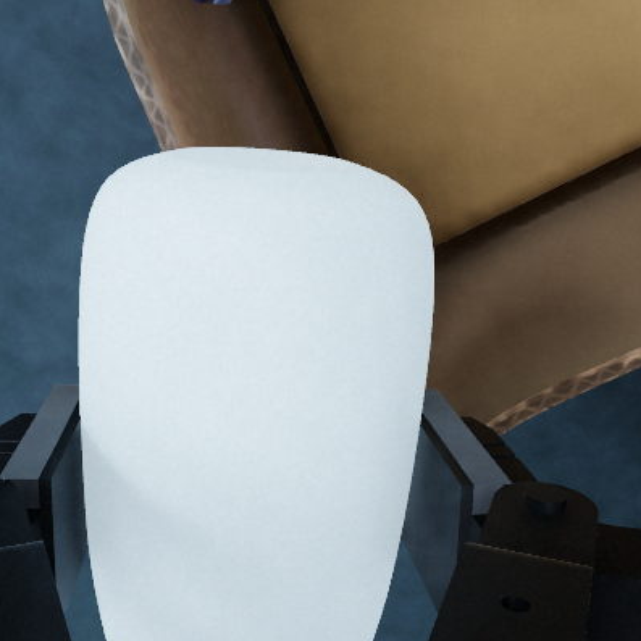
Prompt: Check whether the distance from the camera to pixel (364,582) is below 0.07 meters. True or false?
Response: False.

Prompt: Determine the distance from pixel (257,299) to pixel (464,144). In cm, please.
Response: 15.3

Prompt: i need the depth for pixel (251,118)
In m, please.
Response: 0.217

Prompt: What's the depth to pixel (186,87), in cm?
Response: 17.9

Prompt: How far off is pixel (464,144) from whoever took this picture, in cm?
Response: 25.4

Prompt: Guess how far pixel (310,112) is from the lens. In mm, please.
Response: 313

